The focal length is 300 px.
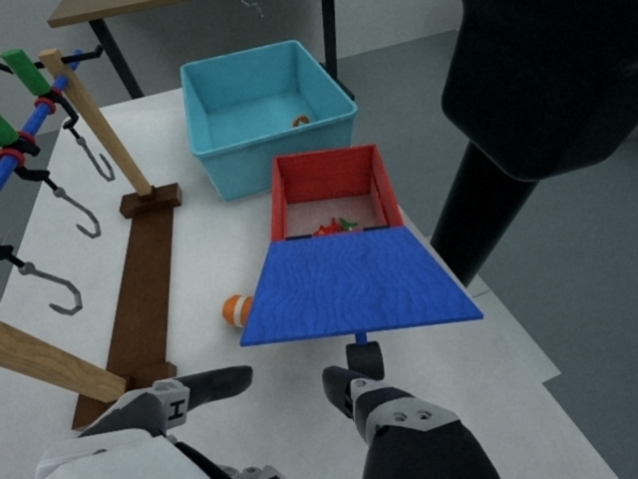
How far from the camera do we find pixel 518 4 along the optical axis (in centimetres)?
30.0

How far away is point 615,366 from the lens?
0.928m

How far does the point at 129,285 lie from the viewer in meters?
0.377

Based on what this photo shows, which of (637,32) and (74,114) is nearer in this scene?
(637,32)

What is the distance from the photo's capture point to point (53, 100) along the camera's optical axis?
28.7 cm

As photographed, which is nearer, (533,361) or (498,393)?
(498,393)

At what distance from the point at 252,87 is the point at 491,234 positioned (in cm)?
55.0

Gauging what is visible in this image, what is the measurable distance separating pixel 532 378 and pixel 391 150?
157.3 centimetres

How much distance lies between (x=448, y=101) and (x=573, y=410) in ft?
3.168

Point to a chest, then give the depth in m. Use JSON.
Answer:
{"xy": [380, 297], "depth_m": 0.185}

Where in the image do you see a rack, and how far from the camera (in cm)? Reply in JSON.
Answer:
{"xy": [141, 309], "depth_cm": 35.4}

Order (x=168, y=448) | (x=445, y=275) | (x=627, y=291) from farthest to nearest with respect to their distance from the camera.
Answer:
(x=627, y=291)
(x=445, y=275)
(x=168, y=448)

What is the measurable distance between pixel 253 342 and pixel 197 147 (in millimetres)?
334

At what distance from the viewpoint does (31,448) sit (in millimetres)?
278

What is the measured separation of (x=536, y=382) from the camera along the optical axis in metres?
0.275

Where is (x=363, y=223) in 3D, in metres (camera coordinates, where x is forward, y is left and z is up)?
(0.408, -0.060, 0.022)

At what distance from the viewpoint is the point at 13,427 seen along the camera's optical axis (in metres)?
0.290

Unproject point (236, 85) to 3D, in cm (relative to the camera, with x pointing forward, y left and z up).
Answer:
(61.5, 16.6, 31.1)

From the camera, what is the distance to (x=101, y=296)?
1.232 ft
